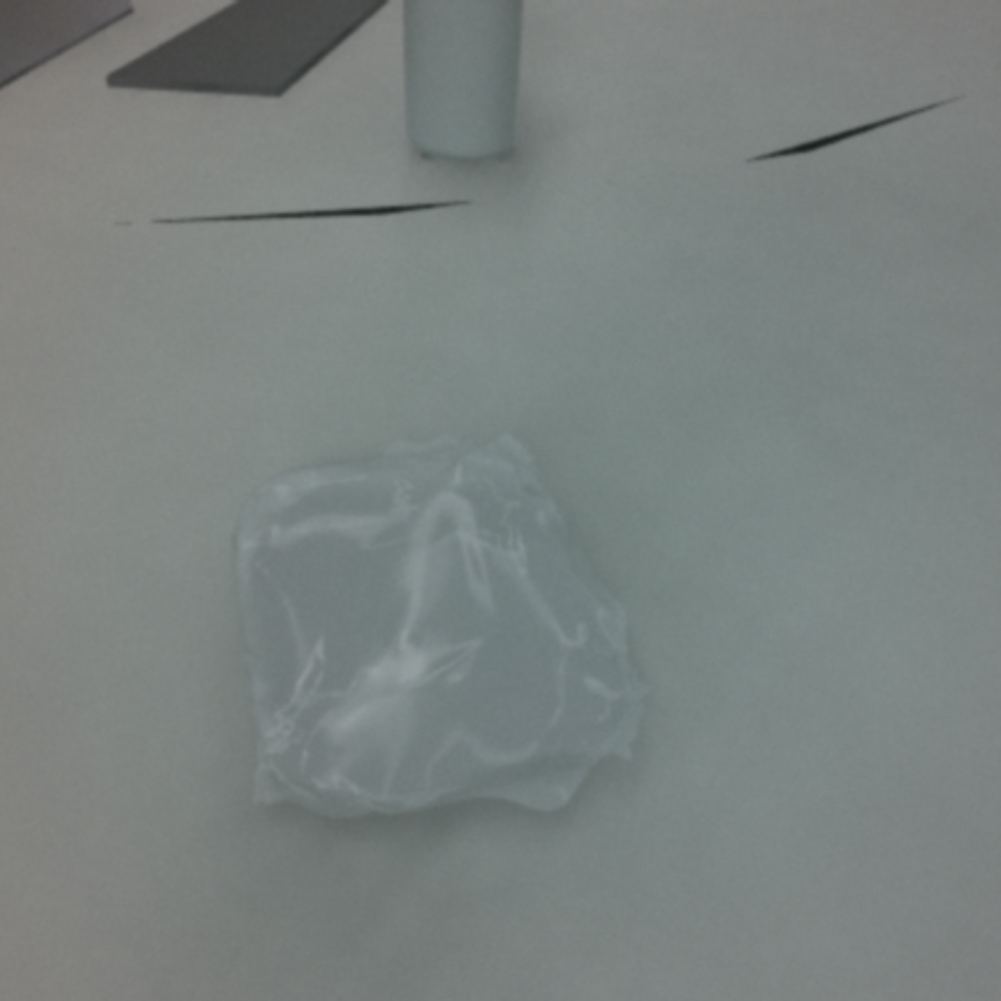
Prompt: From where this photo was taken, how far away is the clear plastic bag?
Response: 29.6 centimetres

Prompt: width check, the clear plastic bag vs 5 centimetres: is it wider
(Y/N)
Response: Y

